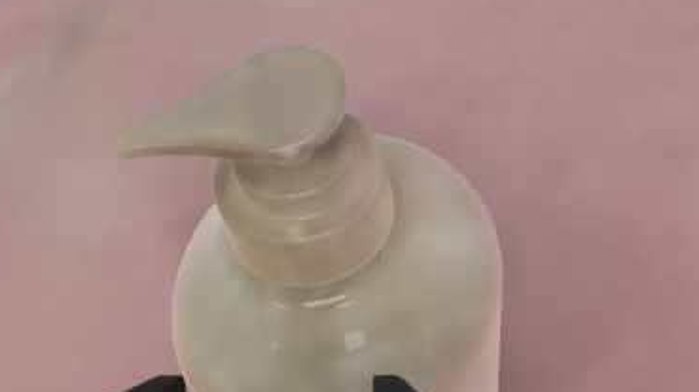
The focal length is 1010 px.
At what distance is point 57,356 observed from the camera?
345mm

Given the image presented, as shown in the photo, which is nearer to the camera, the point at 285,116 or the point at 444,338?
the point at 285,116

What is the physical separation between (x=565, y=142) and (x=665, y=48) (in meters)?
0.060

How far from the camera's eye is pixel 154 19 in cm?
43.1

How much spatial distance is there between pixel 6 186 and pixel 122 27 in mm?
87

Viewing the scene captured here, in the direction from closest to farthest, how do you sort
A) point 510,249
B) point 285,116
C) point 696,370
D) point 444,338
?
point 285,116
point 444,338
point 696,370
point 510,249

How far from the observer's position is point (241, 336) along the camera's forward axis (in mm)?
200

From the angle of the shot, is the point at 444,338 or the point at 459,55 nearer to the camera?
the point at 444,338

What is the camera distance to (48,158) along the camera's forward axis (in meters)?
0.395

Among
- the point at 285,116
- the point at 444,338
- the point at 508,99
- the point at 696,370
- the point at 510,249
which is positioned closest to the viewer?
the point at 285,116

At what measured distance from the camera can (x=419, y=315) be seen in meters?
0.200

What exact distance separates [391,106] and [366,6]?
0.056m

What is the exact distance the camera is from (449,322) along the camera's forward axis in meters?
0.204

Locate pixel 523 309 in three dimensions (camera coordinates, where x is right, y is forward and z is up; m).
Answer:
(0.058, 0.334, -0.037)

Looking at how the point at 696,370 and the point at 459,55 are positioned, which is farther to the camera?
the point at 459,55

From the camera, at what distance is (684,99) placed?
0.372 metres

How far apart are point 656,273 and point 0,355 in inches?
8.74

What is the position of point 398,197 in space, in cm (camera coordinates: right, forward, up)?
(1.0, 20.5, 0.0)

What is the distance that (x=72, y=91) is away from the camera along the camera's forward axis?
0.413 m

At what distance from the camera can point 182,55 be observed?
41.8 cm

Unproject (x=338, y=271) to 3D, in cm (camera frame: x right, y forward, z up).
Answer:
(-0.2, 19.1, -1.4)

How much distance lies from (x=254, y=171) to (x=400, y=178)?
3.9 centimetres
